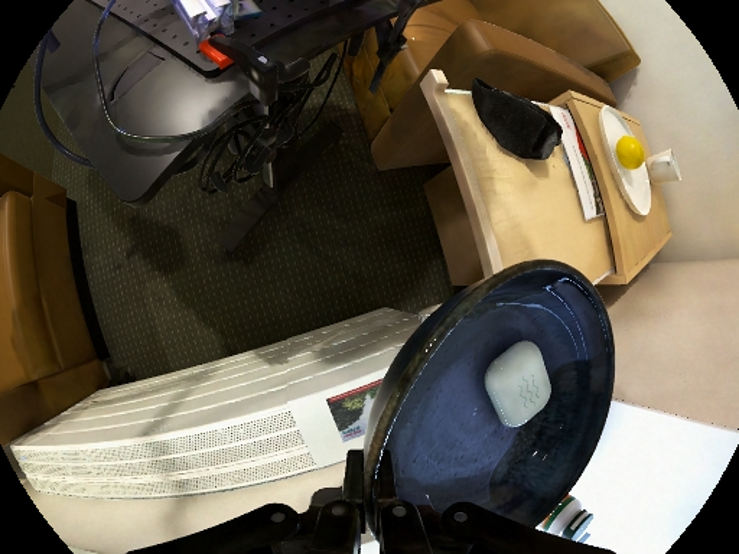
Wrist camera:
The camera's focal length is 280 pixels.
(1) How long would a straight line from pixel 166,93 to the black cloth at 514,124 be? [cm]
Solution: Around 41.1 cm
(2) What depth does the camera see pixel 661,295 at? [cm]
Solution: Around 42.7 cm
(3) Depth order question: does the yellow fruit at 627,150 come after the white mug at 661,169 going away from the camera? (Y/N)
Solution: N
